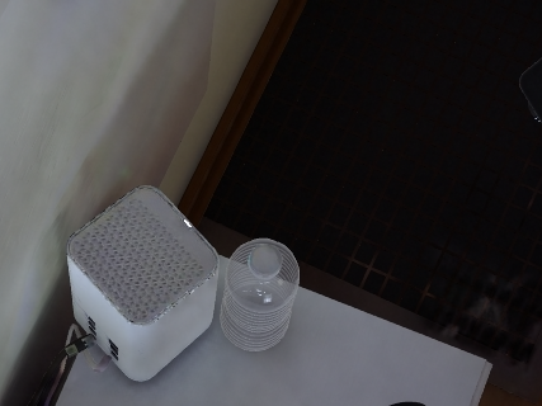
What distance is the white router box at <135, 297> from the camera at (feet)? It's about 6.0 ft away.
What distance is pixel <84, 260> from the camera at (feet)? It's about 6.0 ft away.
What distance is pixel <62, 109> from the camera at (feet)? It's about 5.6 ft away.
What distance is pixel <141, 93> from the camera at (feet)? It's about 6.7 ft away.
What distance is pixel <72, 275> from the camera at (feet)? It's about 6.1 ft away.
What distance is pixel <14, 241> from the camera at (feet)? It's about 5.7 ft away.
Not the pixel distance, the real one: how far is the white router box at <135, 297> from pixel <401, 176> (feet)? My estimate is 3.2 ft.
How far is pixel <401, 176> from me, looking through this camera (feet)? I'd say 9.1 ft.
